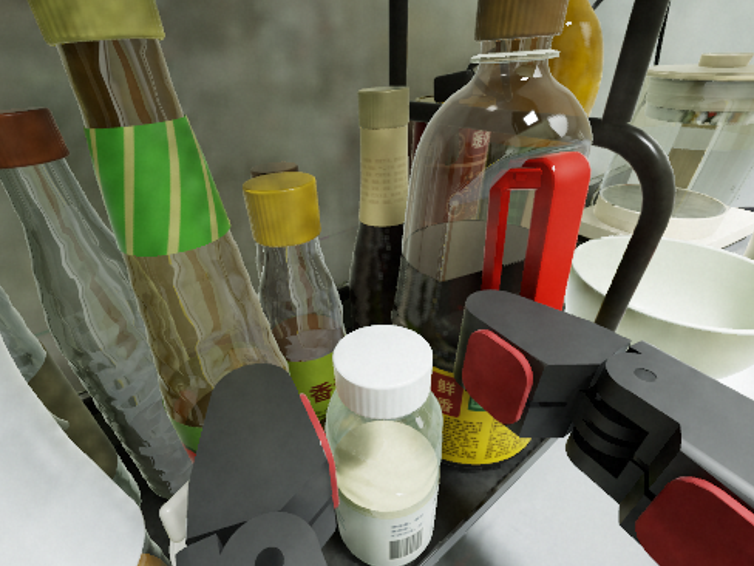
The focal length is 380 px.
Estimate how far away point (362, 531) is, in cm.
17.6
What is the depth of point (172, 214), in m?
0.12
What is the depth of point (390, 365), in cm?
13.7
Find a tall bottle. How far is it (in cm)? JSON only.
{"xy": [187, 226], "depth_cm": 12.3}
